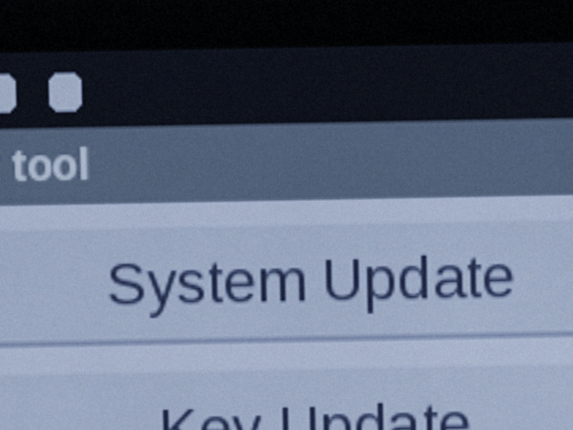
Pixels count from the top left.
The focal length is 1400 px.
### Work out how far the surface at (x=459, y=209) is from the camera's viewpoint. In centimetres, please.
8.5

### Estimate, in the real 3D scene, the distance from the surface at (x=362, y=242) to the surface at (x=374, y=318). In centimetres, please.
0.5

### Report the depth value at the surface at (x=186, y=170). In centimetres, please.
8.6

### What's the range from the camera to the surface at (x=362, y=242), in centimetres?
8.6

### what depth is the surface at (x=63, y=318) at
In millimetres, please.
86

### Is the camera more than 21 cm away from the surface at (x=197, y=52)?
no

